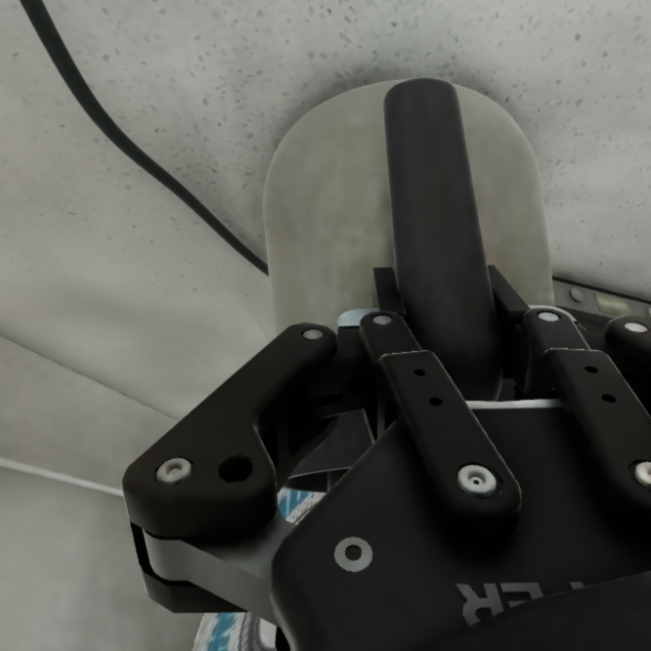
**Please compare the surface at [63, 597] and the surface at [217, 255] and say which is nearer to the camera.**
The surface at [217, 255]

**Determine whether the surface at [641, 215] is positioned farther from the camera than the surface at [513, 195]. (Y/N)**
Y

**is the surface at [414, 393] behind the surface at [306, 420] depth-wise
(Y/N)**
N

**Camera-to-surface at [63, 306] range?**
About 17.0 inches

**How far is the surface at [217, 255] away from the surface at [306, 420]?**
About 10.6 inches

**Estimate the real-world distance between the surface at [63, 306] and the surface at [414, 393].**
About 16.6 inches

